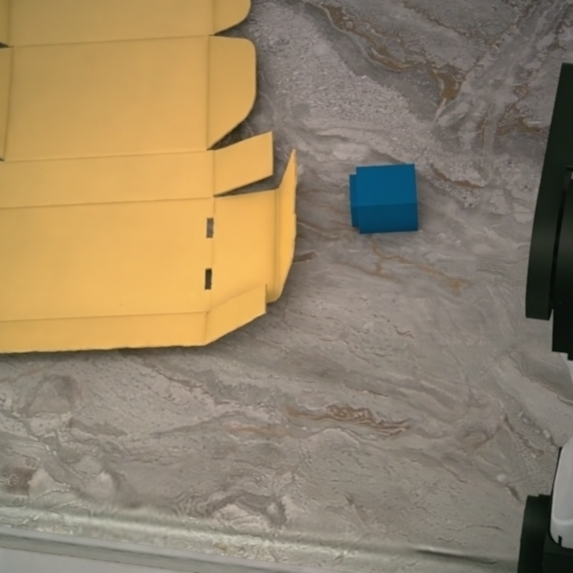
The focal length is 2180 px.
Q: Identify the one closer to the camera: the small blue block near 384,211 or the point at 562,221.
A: point at 562,221
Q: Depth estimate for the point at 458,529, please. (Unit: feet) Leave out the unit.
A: 4.3
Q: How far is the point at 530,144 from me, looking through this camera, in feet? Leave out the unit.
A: 4.8
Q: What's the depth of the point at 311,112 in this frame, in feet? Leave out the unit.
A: 4.9
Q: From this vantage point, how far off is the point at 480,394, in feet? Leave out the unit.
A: 4.4
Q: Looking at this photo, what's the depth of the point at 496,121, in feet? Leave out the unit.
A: 4.8
